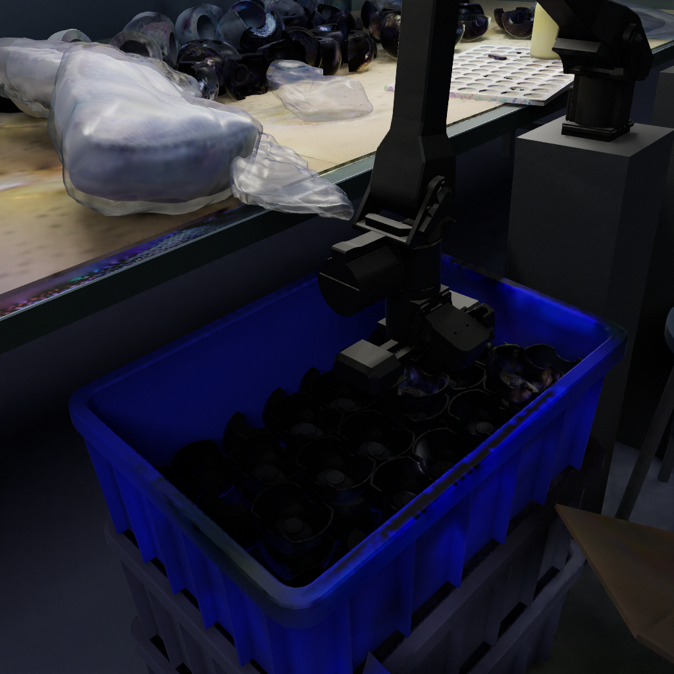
- What's the range from the camera to the large clear bags @ (97, 124)?
- 59.7 cm
- What's the range from the camera to the black half shell @ (303, 524)?
- 77.1 cm
- What's the range from the camera to the small clear bag @ (328, 103)?
- 98.4 cm
- What's the range from the camera to point (71, 542)?
- 134.9 cm
